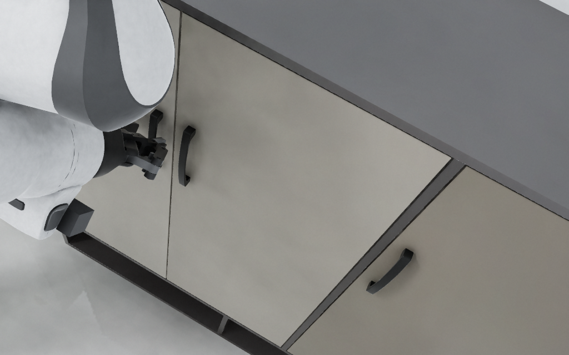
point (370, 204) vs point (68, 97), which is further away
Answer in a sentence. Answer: The farther one is point (370, 204).
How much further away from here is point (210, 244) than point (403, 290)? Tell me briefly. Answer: Around 17.3 centimetres, I think.
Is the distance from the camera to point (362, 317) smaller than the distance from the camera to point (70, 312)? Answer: yep
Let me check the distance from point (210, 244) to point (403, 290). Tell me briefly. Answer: About 33.3 centimetres, straight-line.
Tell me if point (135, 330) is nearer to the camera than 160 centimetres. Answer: yep
